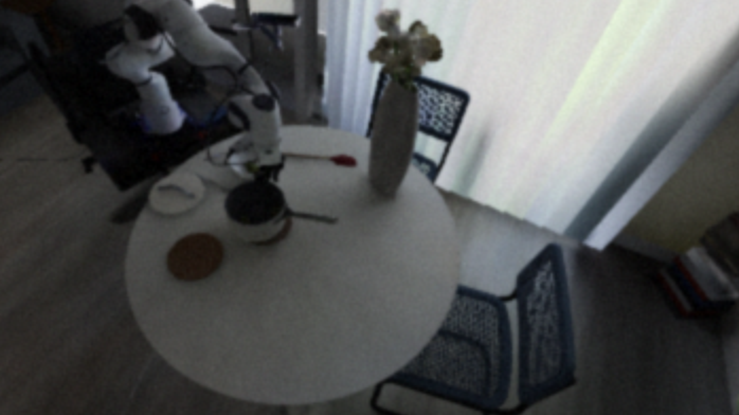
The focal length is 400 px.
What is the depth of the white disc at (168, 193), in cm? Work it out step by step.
Actual span ~ 19.3 cm
Opposite edges: (150, 193), (202, 193)
Span in the image = 202 - 150 = 52 px
Depth = focal length * actual span / span in the image = 400 * 19.3 / 52 = 148.5 cm
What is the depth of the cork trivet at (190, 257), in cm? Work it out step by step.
Actual span ~ 17.8 cm
Opposite edges: (167, 257), (222, 257)
Span in the image = 222 - 167 = 55 px
Depth = focal length * actual span / span in the image = 400 * 17.8 / 55 = 129.5 cm
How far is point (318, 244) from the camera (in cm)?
137.4
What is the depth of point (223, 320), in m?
1.187
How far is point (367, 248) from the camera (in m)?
1.365
